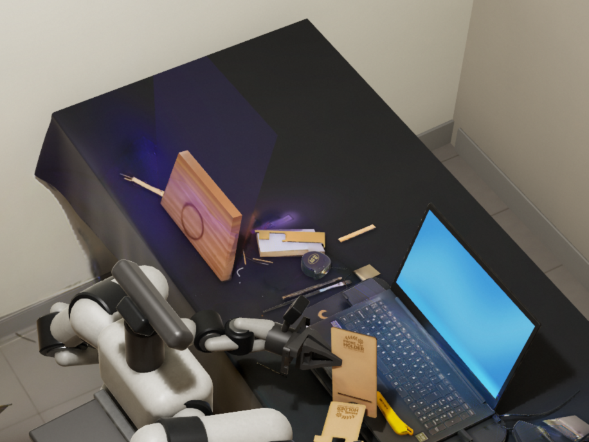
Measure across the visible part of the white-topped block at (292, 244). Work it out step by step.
True size ≈ 13.6 cm
Opposite edges: (258, 244), (321, 244)
Size in pixels = 321 − 258 = 63 px
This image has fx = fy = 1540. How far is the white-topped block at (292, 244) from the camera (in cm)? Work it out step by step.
Depth = focal length × true size ÷ size in pixels = 1540 × 13.6 ÷ 63 = 332.4 cm
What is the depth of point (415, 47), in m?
4.258
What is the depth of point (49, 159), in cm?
366.2
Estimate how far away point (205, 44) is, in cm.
376.9
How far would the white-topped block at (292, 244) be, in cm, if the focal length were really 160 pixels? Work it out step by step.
Depth = focal length × true size ÷ size in pixels = 160 × 13.6 ÷ 63 = 34.5 cm
